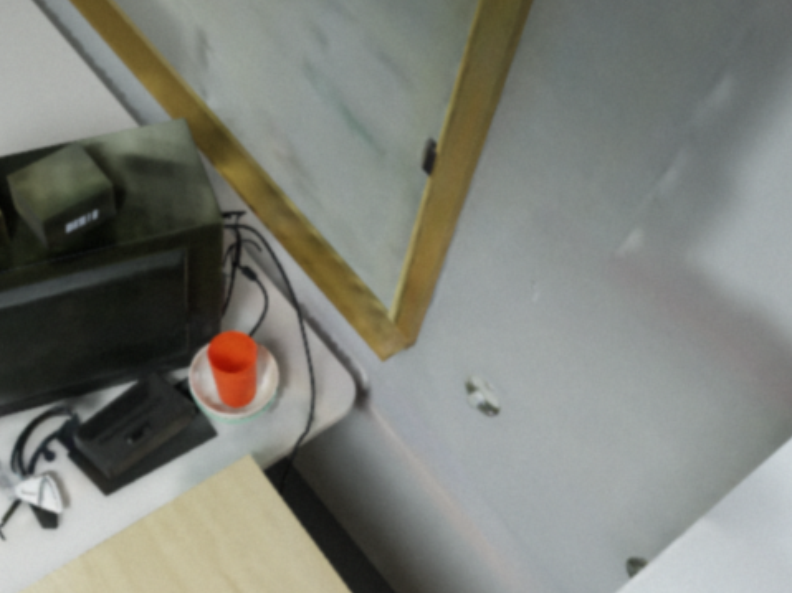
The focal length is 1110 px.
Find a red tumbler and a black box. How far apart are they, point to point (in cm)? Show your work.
Red tumbler: at (238, 389), depth ≈ 183.9 cm
Black box: at (138, 431), depth ≈ 184.4 cm
Gap across the image ≈ 18.2 cm
Depth gap = 184.4 − 183.9 = 0.5 cm
Distance = √(gap across the image² + depth gap²) = √(18.2² + 0.5²) = 18.2 cm
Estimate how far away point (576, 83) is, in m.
1.171
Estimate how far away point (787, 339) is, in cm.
112.4
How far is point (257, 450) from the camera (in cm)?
191.2
